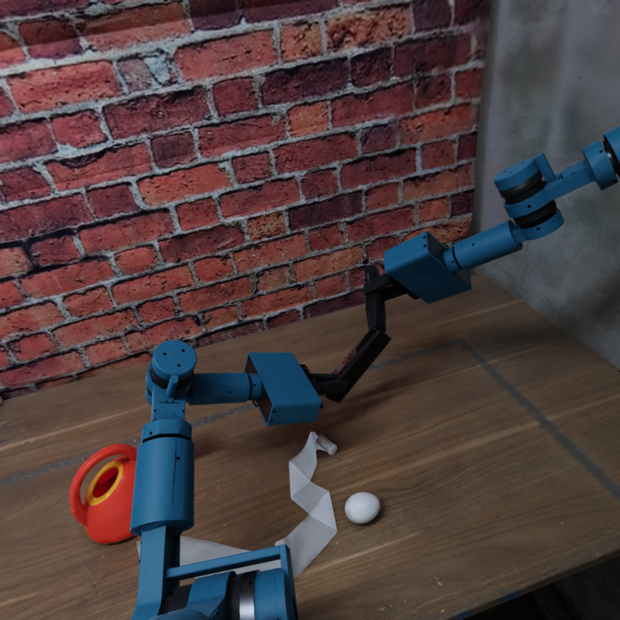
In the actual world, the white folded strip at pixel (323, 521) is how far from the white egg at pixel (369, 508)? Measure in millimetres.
80 mm
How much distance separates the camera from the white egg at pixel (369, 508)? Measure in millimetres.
626 mm
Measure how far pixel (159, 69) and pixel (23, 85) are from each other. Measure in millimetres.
234 mm
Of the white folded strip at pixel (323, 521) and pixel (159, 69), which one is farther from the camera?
pixel (159, 69)
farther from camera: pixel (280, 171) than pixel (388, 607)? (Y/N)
Y
